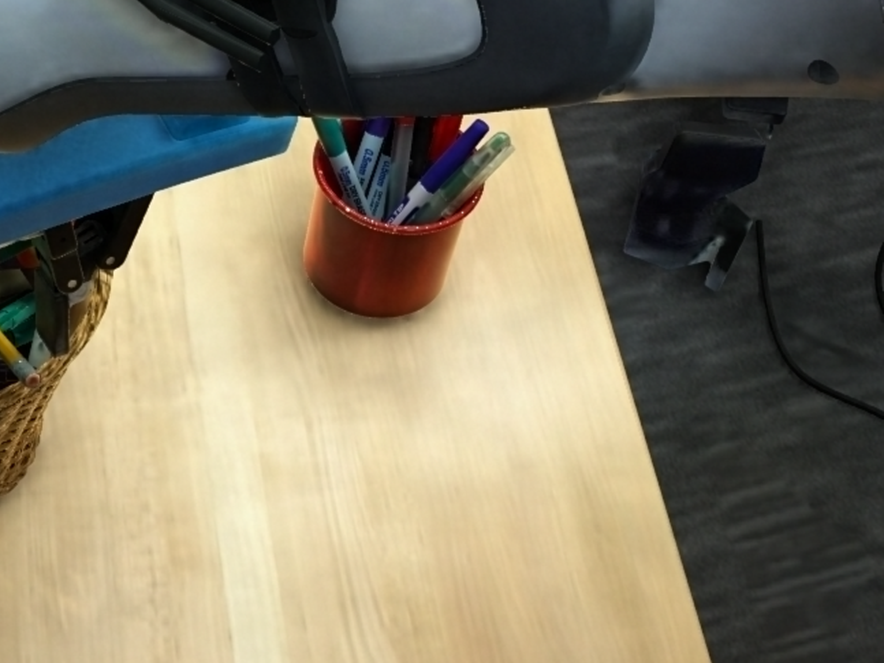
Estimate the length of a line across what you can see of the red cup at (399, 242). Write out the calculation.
Real span ≈ 7.9 cm
Endpoints: (308, 220), (452, 256)
Span in the image = √((452 - 308)² + (256 - 220)²) = 148 px
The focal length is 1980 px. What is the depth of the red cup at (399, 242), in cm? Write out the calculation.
Distance from the camera = focal length × real span / span in the image = 1980 × 7.9 / 148 = 105.7 cm
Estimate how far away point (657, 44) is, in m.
0.47
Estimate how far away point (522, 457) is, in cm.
103.4
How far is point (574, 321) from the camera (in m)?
1.09
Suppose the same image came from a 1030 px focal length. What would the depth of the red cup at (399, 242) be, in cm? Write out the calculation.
Distance from the camera = focal length × real span / span in the image = 1030 × 7.9 / 148 = 55.0 cm
